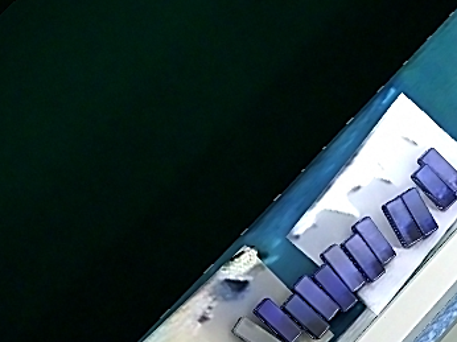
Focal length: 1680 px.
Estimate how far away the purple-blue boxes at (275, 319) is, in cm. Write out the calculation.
Physical size ≈ 14.4 cm
Opposite edges: (258, 303), (295, 339)
Size in pixels = √((295 - 258)² + (339 - 303)²) = 52 px
Distance from the camera = focal length × physical size / size in pixels = 1680 × 14.4 / 52 = 465.2 cm
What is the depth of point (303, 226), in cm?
476.9
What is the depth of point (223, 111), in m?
5.590
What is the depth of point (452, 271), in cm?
371.5
